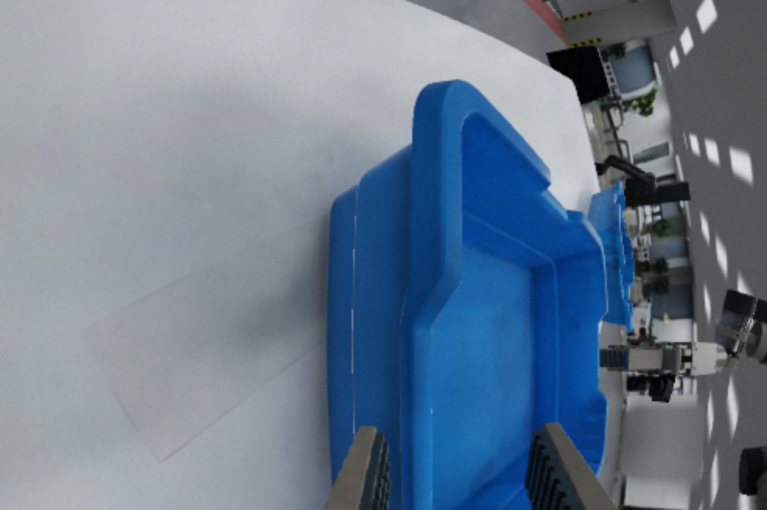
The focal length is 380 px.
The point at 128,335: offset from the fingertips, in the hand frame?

left: 4.0 inches / up: 1.1 inches / forward: 0.3 inches

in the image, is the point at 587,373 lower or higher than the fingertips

higher

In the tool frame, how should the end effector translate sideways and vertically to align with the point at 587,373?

right: 6.0 inches / down: 3.9 inches

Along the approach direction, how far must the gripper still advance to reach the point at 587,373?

9.6 inches

